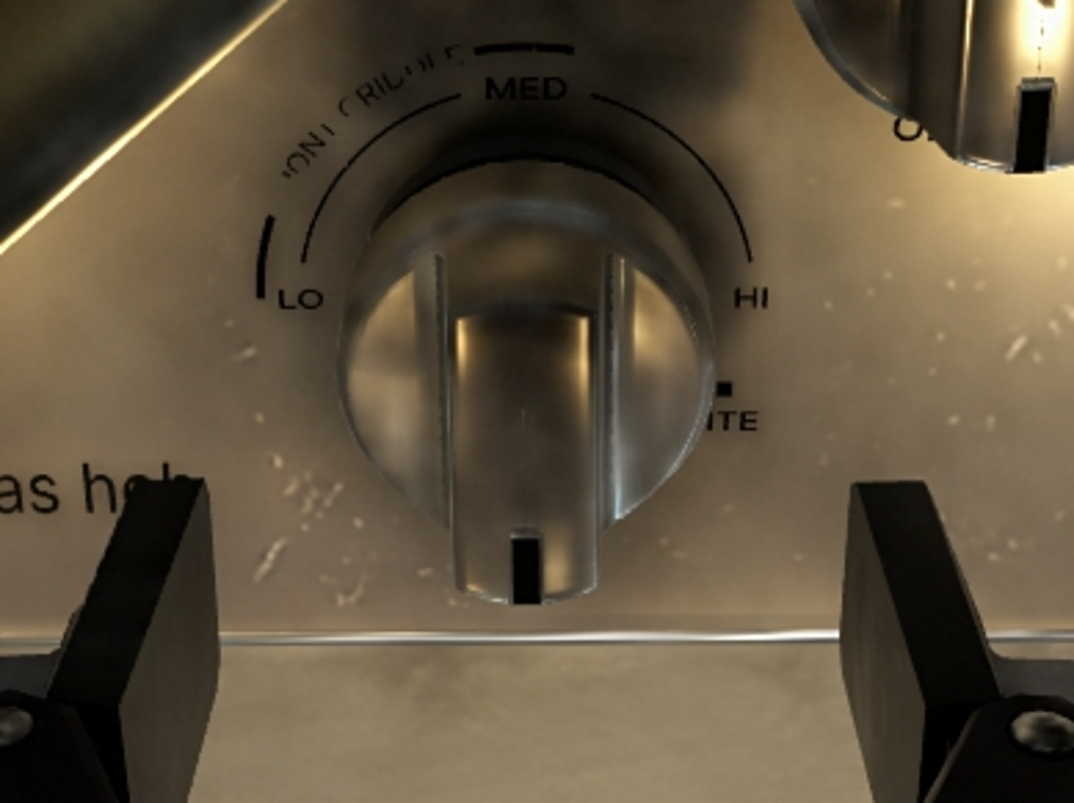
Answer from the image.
Exceeds 0.1 m in width: the stove knob at (556, 318)? True or false?
false
